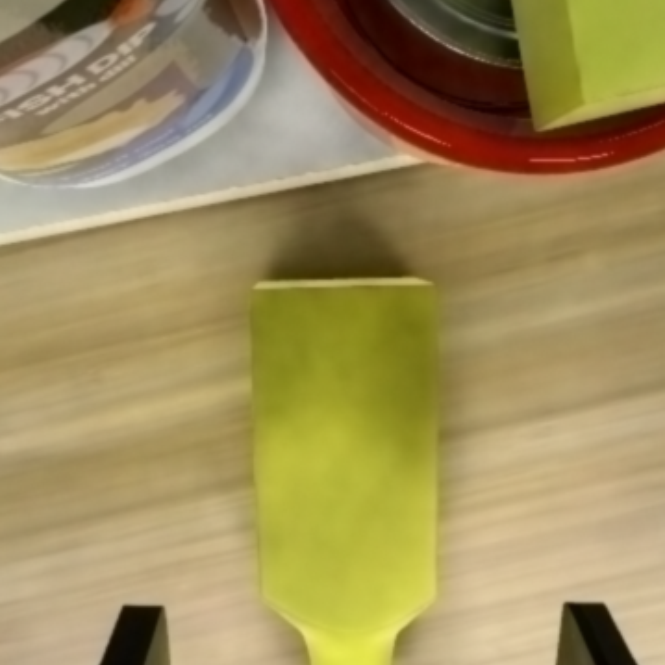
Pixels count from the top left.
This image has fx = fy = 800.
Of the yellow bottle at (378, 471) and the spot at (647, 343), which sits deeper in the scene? The spot at (647, 343).
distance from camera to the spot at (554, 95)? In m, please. About 0.109 metres.
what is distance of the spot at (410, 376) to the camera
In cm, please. About 20.1 centimetres.
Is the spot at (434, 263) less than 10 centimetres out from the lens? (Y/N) N.
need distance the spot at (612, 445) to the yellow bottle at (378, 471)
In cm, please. About 8.8 centimetres.
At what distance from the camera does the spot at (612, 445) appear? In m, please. About 0.249 metres.
